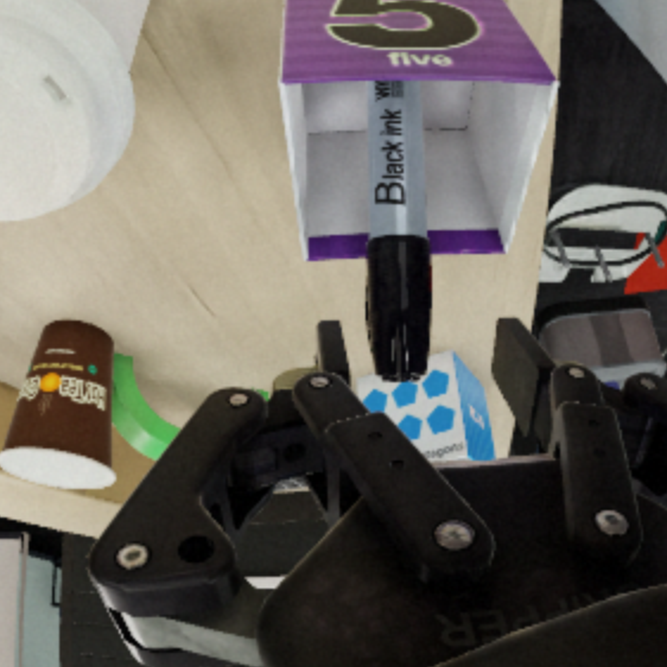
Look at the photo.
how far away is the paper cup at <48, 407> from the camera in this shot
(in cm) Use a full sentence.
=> Looking through the camera, the paper cup at <48, 407> is about 32.2 cm away.
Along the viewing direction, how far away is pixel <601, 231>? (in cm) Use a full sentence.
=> From the viewpoint of this photo, pixel <601, 231> is 157.2 cm away.
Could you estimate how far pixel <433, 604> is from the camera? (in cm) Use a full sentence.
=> The distance between the lens and pixel <433, 604> is 6.8 cm.
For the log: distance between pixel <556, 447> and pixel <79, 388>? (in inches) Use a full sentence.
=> The segment joining pixel <556, 447> and pixel <79, 388> has a length of 12.8 in.
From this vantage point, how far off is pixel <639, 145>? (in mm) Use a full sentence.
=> The z-distance from the camera to pixel <639, 145> is 1259 mm.
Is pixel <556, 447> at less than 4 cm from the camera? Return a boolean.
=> false
